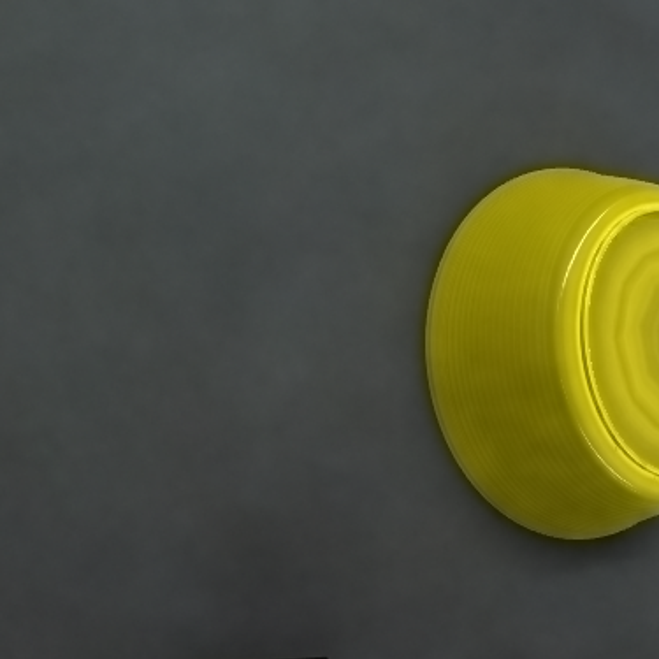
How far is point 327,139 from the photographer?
25.2 cm

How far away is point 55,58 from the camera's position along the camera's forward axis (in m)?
0.24

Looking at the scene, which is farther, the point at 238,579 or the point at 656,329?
the point at 238,579

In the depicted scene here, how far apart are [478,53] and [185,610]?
0.975 feet

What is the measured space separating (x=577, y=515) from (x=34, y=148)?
0.928 ft

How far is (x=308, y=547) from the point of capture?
230 millimetres

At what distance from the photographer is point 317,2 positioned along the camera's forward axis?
0.26 m

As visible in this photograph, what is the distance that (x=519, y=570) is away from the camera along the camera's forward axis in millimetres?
244

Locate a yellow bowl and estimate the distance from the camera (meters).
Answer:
[594,429], 0.188 meters

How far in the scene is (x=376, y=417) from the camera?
9.48 inches

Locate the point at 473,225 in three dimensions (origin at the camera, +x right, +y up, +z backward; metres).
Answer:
(0.063, 0.045, -0.248)

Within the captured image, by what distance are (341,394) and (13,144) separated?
18.5cm

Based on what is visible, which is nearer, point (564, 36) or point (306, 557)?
point (306, 557)

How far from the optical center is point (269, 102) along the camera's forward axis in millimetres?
250

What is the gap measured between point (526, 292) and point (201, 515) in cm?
15.4

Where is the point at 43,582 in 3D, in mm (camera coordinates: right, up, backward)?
(-120, -107, -210)

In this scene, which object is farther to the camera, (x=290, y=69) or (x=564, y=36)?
(x=564, y=36)

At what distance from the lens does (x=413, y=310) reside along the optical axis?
24.9cm
